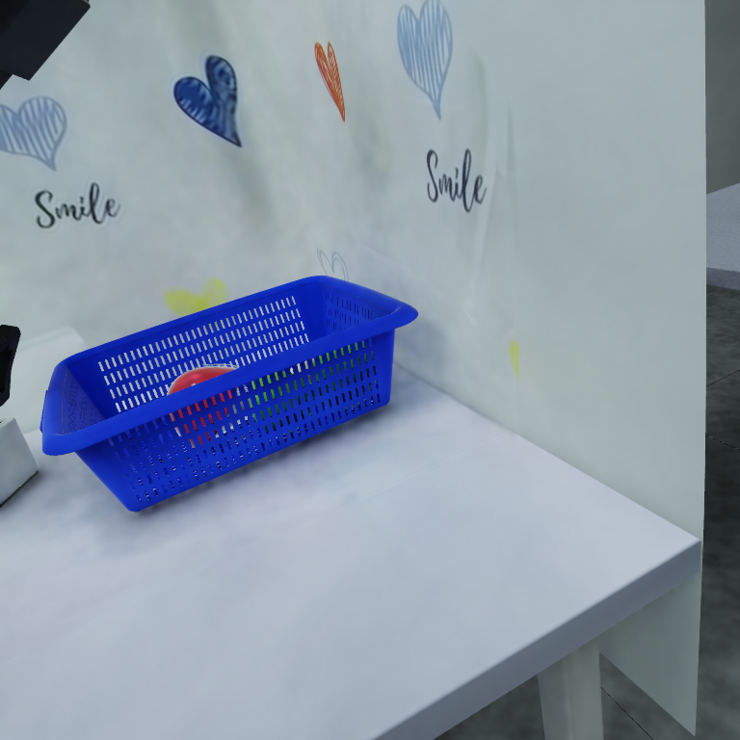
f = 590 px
Distance of the blue basket at pixel (335, 324) from the lens?
(A) 133.6 cm (B) 458.5 cm (C) 247.5 cm (D) 72.1 cm
-> (D)
Which is at a greater distance from the camera, the spot at pixel (729, 456) or the spot at pixel (281, 441)?
(A) the spot at pixel (281, 441) (B) the spot at pixel (729, 456)
-> (B)
Between the spot at pixel (733, 712) and the spot at pixel (426, 695), what's closest to the camera?
(A) the spot at pixel (733, 712) (B) the spot at pixel (426, 695)
-> (B)
Given the spot at pixel (666, 564) and the spot at pixel (429, 687), return the one closer to the camera.
(A) the spot at pixel (666, 564) (B) the spot at pixel (429, 687)
-> (B)
